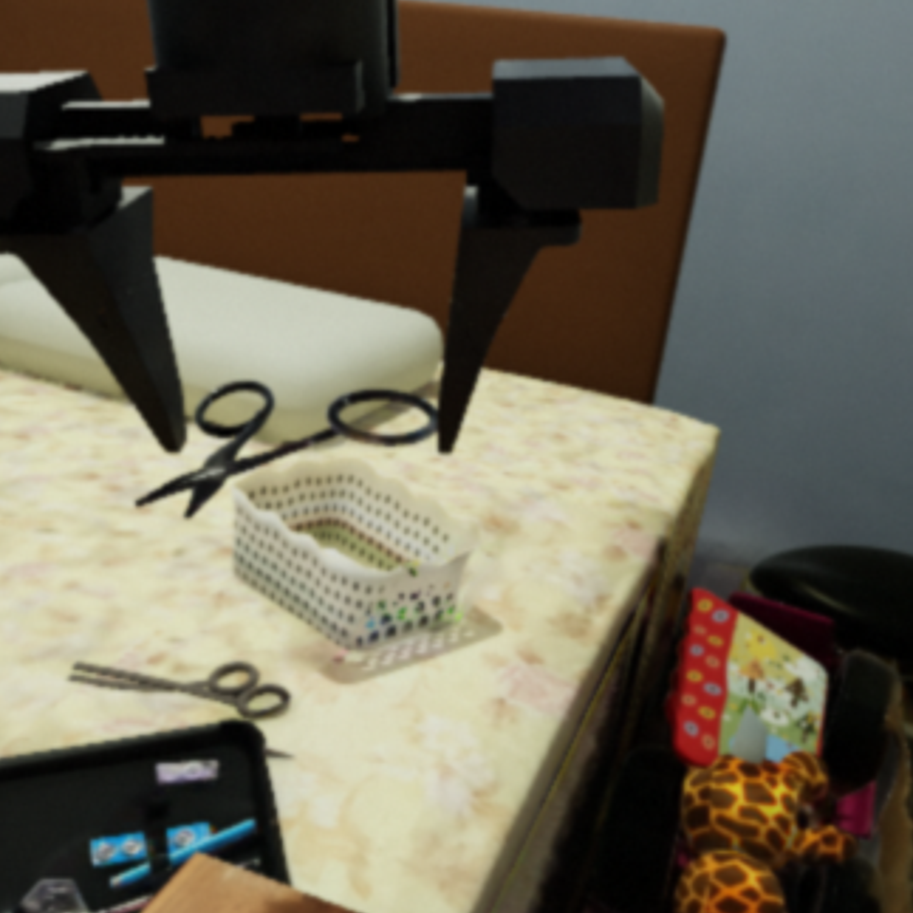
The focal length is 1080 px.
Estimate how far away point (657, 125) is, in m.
0.245
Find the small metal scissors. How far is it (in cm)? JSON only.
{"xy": [219, 467], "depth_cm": 29.5}
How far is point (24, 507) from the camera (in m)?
1.017
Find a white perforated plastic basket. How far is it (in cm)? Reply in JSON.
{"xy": [337, 527], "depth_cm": 97.8}
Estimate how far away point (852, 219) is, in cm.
174.4
